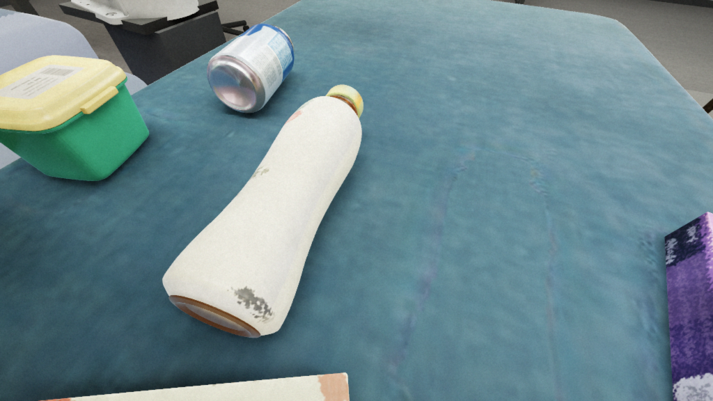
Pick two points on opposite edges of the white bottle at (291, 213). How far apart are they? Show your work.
True size ≈ 16.9 cm
Opposite edges: (204, 322), (361, 127)
Apparent size = √((361 - 204)² + (322 - 127)²) = 250 px
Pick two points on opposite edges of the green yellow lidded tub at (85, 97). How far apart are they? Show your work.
True size ≈ 10.3 cm
Opposite edges: (74, 56), (74, 179)
Apparent size = 179 - 56 = 123 px
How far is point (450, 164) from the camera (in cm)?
27.2
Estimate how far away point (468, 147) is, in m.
0.291
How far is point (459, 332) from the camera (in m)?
0.169
